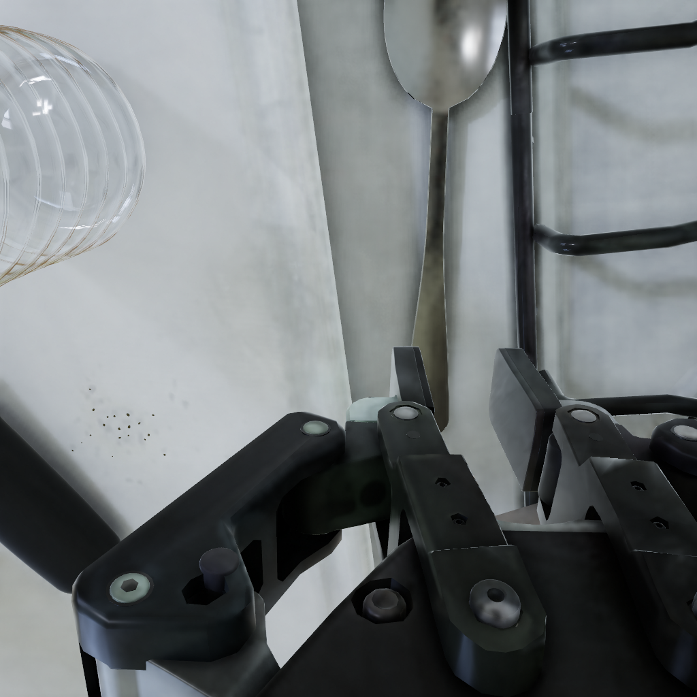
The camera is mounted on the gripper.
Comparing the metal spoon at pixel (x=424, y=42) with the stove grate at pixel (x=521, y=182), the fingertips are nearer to the stove grate.
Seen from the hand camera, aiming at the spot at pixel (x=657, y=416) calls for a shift down.
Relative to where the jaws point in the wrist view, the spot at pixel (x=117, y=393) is 1.0 inches down.
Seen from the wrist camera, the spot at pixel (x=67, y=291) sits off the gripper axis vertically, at 0.5 inches up.
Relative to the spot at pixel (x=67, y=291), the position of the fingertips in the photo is lower.
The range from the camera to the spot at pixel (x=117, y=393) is 8.6 inches.
